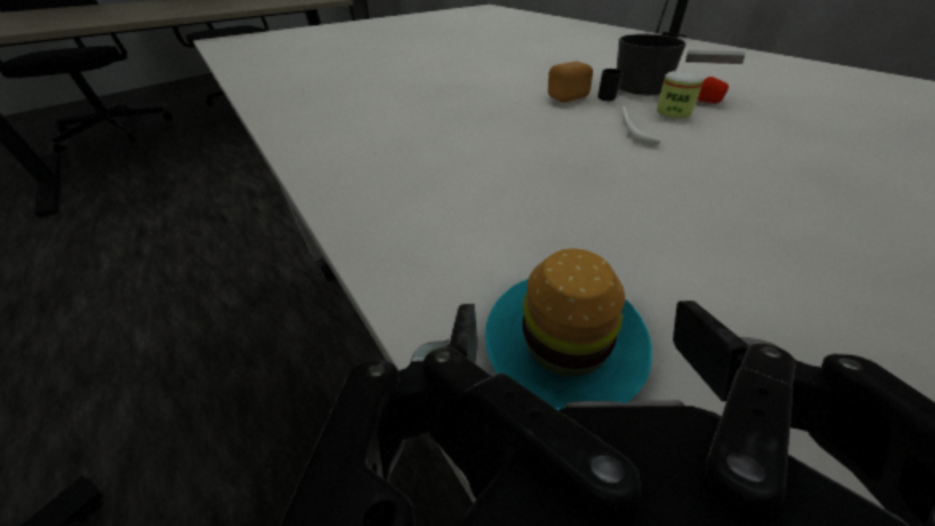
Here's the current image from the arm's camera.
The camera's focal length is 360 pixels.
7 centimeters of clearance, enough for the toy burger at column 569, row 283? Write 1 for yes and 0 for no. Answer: 1
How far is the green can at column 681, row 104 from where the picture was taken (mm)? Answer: 471 millimeters
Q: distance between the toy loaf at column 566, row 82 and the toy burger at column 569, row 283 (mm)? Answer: 419 millimeters
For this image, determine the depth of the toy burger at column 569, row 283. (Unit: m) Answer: 0.172 meters
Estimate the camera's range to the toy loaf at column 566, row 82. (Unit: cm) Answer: 51.2 centimeters
